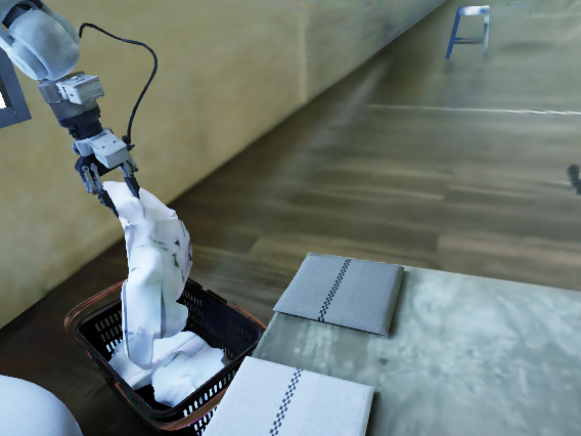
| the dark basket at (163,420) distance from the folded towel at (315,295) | 356 mm |
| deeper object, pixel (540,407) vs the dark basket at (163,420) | The dark basket at (163,420) |
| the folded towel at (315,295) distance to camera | 555 mm |
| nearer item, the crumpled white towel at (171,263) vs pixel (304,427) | Pixel (304,427) |
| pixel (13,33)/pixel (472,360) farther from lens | Pixel (13,33) |
